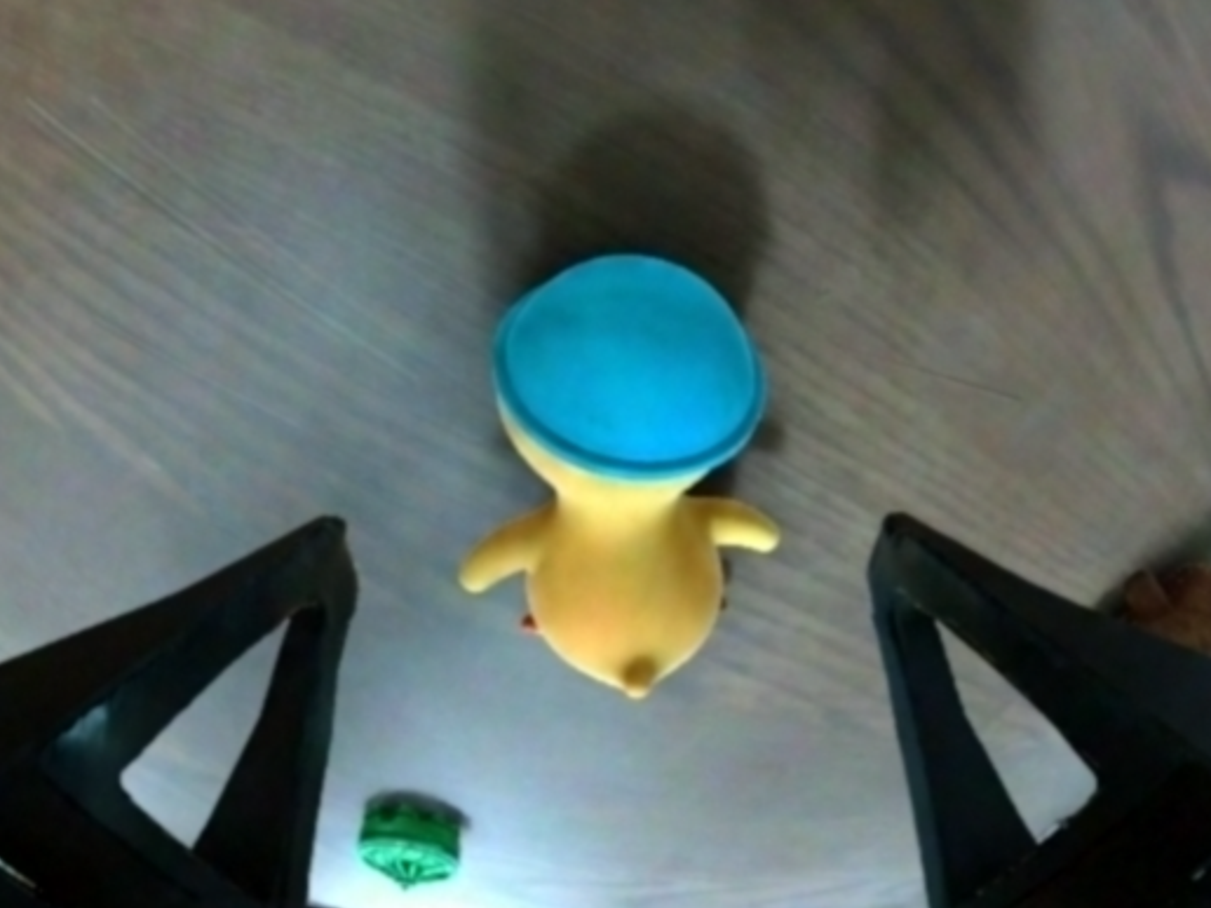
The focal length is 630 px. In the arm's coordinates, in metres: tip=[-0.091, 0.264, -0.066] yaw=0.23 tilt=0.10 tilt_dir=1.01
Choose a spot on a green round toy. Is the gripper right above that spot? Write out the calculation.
Green round toy: at (388, 831)
Going straight down, the gripper lands at: (604, 490)
Offset right in the image ≈ -0.103 m
Offset up in the image ≈ -0.212 m
Image right, in the arm's axes = (cos(yaw), sin(yaw)) = (cos(0.23), sin(0.23)) = (0.974, 0.228)
Image up, in the arm's axes = (-sin(yaw), cos(yaw)) = (-0.228, 0.974)
Move = offset right × image right + offset up × image up = -0.103 × (0.974, 0.228) + (-0.212) × (-0.228, 0.974) = (-0.052, -0.230) m
Goal = tip + move = (-0.091, 0.264) + (-0.052, -0.230) = (-0.143, 0.034) m
Length of the move = √((-0.052)² + (-0.230)²) = 0.236 m
Lined up (within 0.02 m)? 0.236 ≥ 0.02, so no
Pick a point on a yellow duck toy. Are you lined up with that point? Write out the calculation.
Yellow duck toy: at (634, 606)
Going straight down, the gripper lands at: (604, 490)
Offset right in the image ≈ 0.005 m
Offset up in the image ≈ -0.030 m
Image right, in the arm's axes = (cos(yaw), sin(yaw)) = (cos(0.23), sin(0.23)) = (0.974, 0.228)
Image up, in the arm's axes = (-sin(yaw), cos(yaw)) = (-0.228, 0.974)
Move = offset right × image right + offset up × image up = 0.005 × (0.974, 0.228) + (-0.030) × (-0.228, 0.974) = (0.012, -0.028) m
Goal = tip + move = (-0.091, 0.264) + (0.012, -0.028) = (-0.079, 0.236) m
Length of the move = √(0.012² + (-0.028)²) = 0.030 m
Lined up (within 0.02 m)? 0.030 ≥ 0.02, so no
